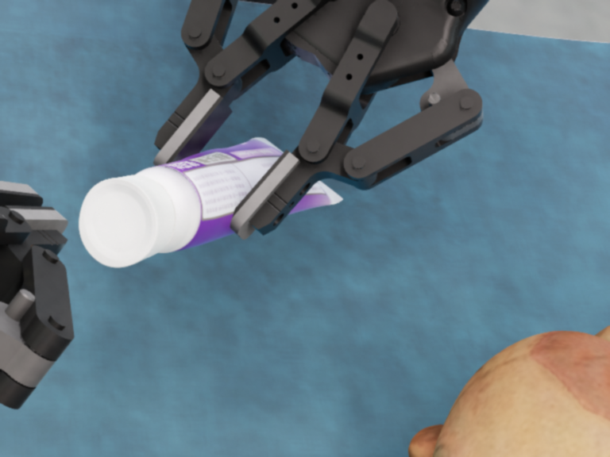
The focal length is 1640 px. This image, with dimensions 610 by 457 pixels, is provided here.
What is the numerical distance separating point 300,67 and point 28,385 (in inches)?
19.63

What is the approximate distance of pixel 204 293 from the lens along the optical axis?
2.542 ft

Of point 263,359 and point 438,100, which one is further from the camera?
point 263,359

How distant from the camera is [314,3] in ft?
2.104

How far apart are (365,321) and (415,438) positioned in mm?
137

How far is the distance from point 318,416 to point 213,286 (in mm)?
83

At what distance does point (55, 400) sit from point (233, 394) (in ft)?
0.270

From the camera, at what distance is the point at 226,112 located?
26.04 inches

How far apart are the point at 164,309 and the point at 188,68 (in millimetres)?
166

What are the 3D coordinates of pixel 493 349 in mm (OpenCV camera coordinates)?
(93, 60, 811)

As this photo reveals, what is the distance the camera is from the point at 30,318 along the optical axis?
42.6 centimetres

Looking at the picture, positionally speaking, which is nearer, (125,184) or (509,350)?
(125,184)

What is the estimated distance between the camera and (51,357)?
16.70 inches

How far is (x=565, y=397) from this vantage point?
1.995 feet

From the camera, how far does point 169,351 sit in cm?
74.6

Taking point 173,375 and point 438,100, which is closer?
point 438,100

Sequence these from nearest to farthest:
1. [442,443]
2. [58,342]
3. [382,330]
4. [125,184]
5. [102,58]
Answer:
[58,342] → [125,184] → [442,443] → [382,330] → [102,58]

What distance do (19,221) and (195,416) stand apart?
26.5cm

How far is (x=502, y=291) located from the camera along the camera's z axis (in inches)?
33.03

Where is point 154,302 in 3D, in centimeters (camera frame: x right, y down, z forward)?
(-7.0, 3.5, 76.1)

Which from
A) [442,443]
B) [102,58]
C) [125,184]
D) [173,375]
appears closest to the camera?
[125,184]

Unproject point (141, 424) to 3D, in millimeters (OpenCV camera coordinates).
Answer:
(-71, 86, 715)

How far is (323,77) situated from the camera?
0.903 meters
